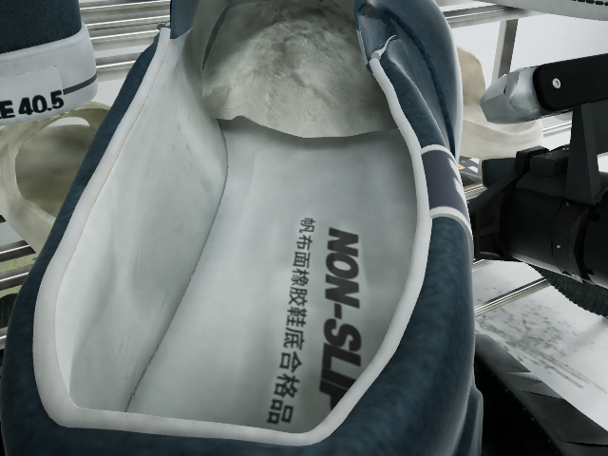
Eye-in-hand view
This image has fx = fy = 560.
How far away does the spot at (234, 103) sit from the point where this was shot? In inches, please. Round it. -> 6 in
Is the spot at (326, 304) farther from the camera than the spot at (205, 85), or is it the other way around? -> The spot at (205, 85)
what is distance of the spot at (127, 380) to the camera
In inches, please. Round it. -> 4 in
How far does the spot at (188, 13) lie from the point of view of this shot? In inches, please. Round it. -> 5 in
Guess how far the spot at (100, 137) is from the lens. In inches, please. Round it. -> 4 in
How far off is the spot at (205, 85) from the spot at (31, 324)? In inches, please. Round it. -> 5 in
Does the spot at (31, 324) sit beyond the 3.9 in mark from the camera? Yes or no? -> No
